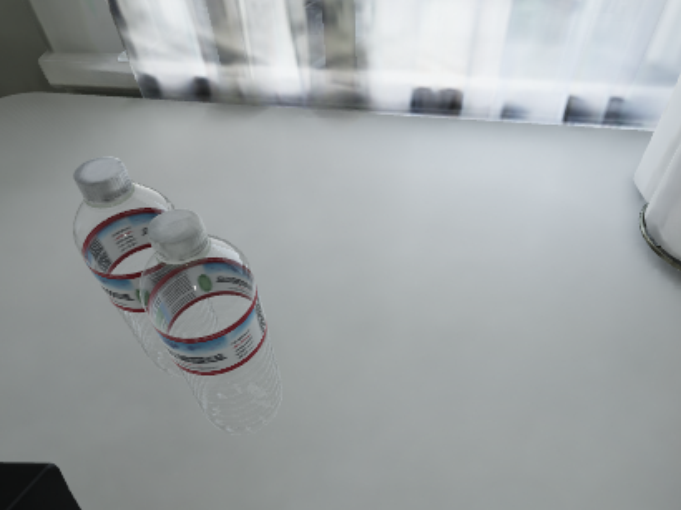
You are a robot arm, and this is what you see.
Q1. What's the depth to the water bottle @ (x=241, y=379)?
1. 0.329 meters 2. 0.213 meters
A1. 1

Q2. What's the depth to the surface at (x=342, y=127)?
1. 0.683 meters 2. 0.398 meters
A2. 1

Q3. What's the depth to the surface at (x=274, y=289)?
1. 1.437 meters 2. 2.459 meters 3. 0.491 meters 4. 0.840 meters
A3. 3

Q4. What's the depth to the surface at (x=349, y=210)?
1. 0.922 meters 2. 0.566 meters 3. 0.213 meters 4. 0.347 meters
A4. 2

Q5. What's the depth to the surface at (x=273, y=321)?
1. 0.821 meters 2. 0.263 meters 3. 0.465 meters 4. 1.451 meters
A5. 3

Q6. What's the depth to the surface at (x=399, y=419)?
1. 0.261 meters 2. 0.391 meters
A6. 2

